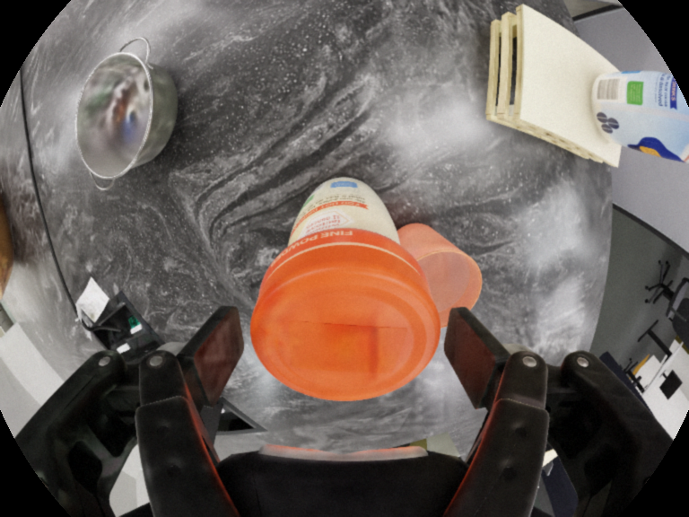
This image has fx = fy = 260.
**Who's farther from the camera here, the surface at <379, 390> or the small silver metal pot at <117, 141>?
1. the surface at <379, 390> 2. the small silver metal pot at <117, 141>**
2

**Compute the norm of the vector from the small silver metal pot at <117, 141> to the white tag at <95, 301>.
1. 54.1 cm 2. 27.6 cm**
2

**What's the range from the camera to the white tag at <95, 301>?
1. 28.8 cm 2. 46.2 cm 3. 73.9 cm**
1

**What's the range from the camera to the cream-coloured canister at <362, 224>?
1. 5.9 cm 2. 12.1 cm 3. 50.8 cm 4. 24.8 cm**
2

